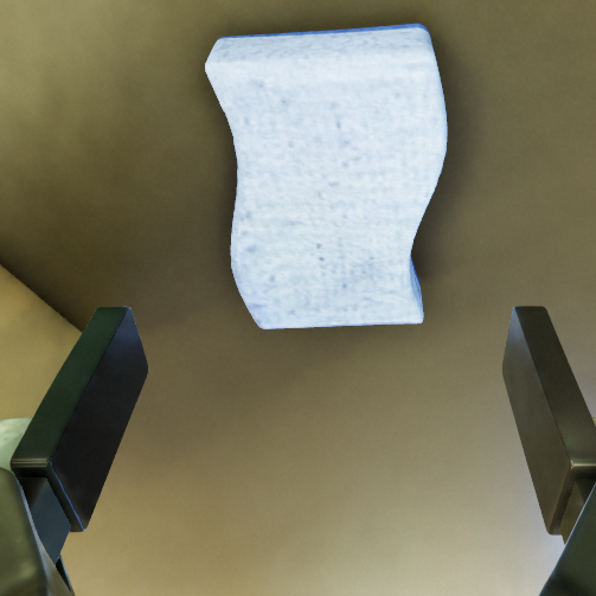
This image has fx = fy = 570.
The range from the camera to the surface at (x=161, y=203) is 21.4 cm.
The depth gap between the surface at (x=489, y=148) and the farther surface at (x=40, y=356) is 6.7 cm.
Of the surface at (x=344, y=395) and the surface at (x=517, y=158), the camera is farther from the surface at (x=344, y=395).
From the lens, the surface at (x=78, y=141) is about 19.7 cm away.
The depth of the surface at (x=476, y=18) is 15.1 cm.
